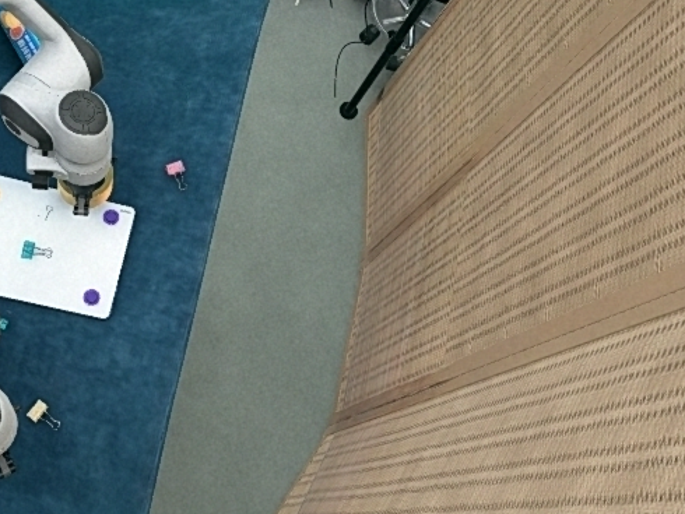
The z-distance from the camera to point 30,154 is 1.272 meters.
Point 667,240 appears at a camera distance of 1.069 meters.
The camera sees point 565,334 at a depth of 1.242 meters.
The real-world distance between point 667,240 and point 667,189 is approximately 0.074 meters.
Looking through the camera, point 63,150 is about 1.197 meters away.
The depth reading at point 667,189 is 1.097 meters.
